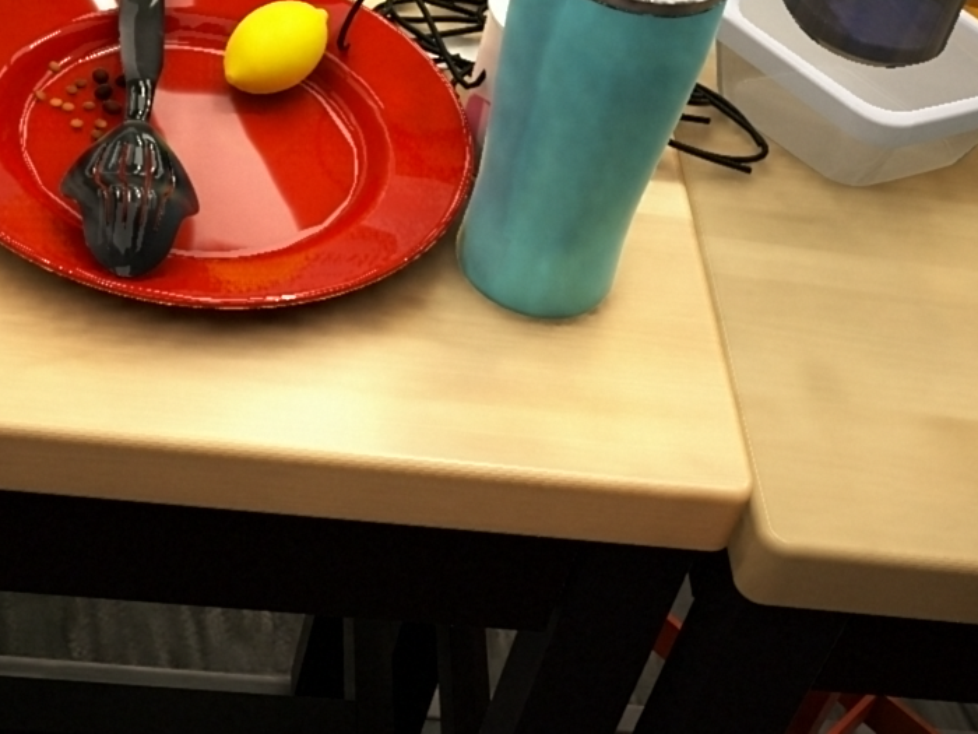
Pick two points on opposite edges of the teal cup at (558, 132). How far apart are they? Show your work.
Real span ≈ 7.5 cm
Edge pixels: (489, 112), (657, 162)
Span in pixels = √((657 - 489)² + (162 - 112)²) = 175 px
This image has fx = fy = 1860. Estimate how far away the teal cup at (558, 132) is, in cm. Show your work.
Depth = focal length · real span / span in pixels = 1860 · 7.5 / 175 = 79.7 cm
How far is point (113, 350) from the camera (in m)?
0.77
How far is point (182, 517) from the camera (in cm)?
78.2
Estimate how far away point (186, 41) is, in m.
0.93
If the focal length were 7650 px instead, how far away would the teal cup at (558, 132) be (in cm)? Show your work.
Depth = focal length · real span / span in pixels = 7650 · 7.5 / 175 = 327.9 cm
